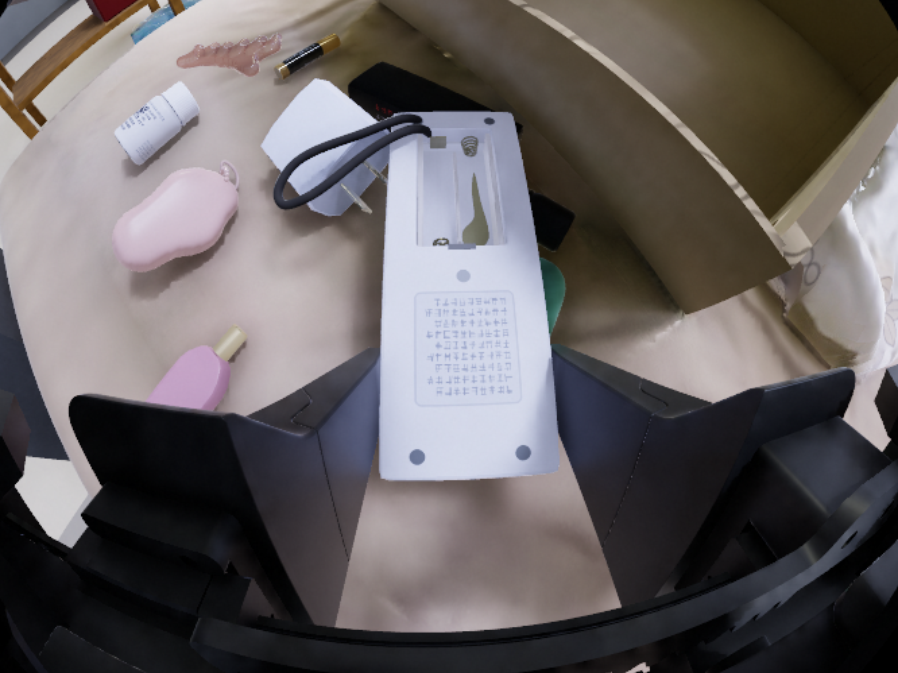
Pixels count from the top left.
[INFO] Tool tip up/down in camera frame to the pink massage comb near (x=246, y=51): Up
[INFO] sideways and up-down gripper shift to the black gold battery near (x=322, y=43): Left by 7 cm, then up by 13 cm
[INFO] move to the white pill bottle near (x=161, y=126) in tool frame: Left by 15 cm, then up by 9 cm, then forward by 9 cm
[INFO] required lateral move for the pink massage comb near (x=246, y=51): Left
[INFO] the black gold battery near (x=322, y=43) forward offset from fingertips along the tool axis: 14 cm
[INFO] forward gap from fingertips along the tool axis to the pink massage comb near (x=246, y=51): 14 cm
